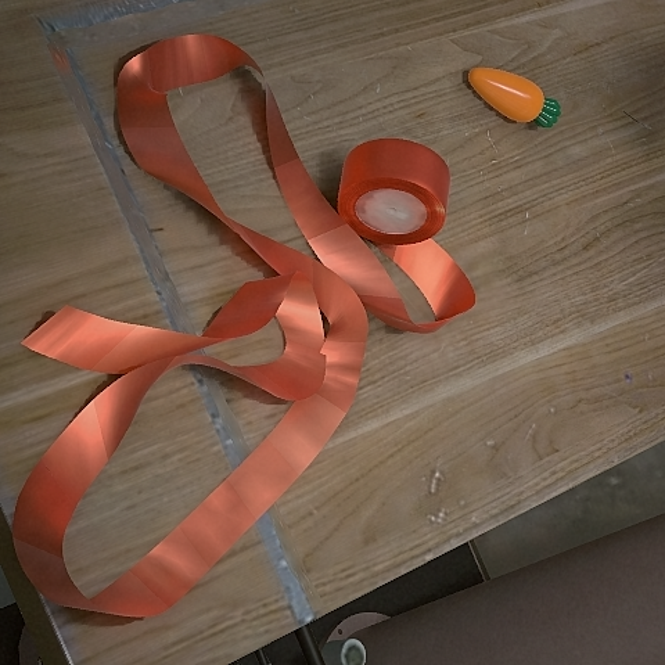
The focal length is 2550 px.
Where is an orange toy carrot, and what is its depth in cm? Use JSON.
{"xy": [522, 104], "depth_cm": 217.9}
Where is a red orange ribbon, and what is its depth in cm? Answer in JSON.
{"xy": [401, 189], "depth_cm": 194.9}
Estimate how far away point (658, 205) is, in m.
2.336
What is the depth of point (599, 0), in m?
2.379
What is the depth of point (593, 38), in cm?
235.0
